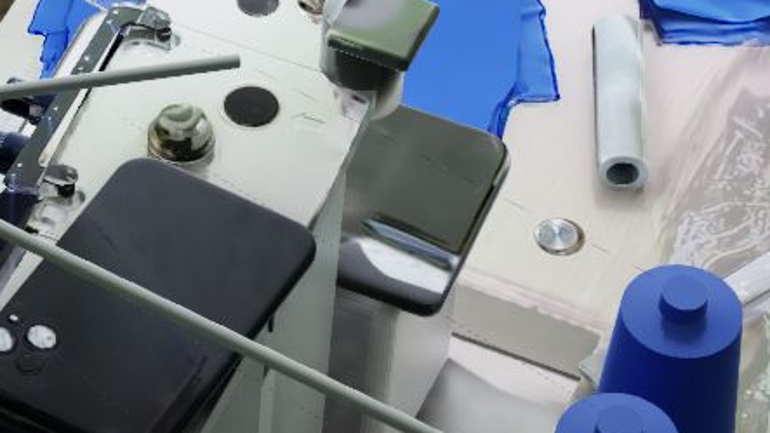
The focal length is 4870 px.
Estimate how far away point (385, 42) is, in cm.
214.8
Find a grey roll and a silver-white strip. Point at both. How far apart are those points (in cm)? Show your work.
Grey roll: pixel (612, 173), depth ≈ 248.7 cm
Silver-white strip: pixel (767, 268), depth ≈ 243.6 cm
Difference in the image plane ≈ 8.8 cm
Depth difference = 248.7 - 243.6 = 5.1 cm
Straight-line distance = sqrt(difference in the image plane^2 + depth difference^2) = sqrt(8.8^2 + 5.1^2) = 10.2 cm
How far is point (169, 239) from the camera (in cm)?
208.9
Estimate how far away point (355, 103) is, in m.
2.170
